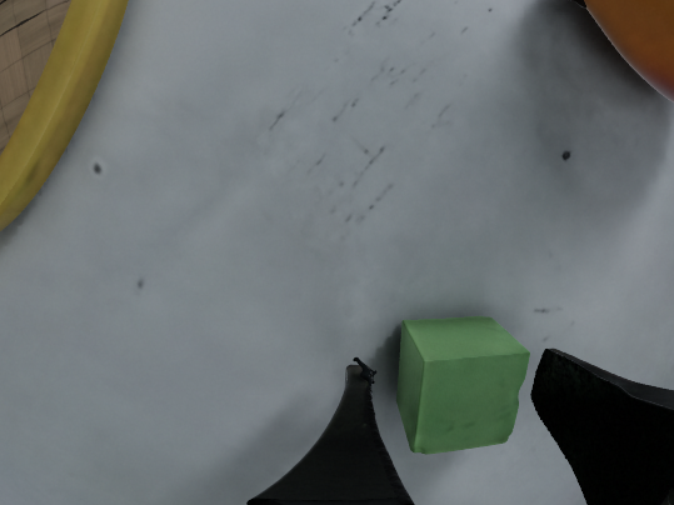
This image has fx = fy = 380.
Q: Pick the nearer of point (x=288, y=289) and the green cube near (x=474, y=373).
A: the green cube near (x=474, y=373)
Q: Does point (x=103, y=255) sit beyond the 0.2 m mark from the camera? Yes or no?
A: no
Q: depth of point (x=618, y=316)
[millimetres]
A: about 137 mm
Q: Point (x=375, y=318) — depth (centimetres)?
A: about 13.2 cm
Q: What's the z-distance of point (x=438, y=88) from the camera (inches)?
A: about 4.7 in
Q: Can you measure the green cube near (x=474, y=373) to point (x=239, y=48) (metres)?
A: about 0.129 m
